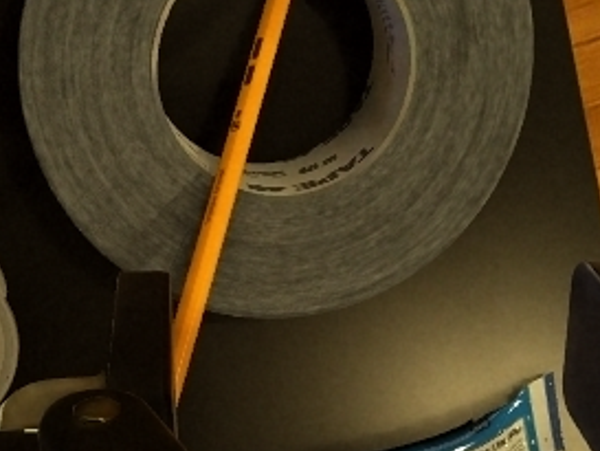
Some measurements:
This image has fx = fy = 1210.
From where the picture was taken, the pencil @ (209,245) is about 354 millimetres away.
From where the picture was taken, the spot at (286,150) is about 419 millimetres away.
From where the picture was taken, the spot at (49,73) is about 353 millimetres away.
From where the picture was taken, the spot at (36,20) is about 349 millimetres away.
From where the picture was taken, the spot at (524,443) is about 455 millimetres away.
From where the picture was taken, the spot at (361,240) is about 380 millimetres away.
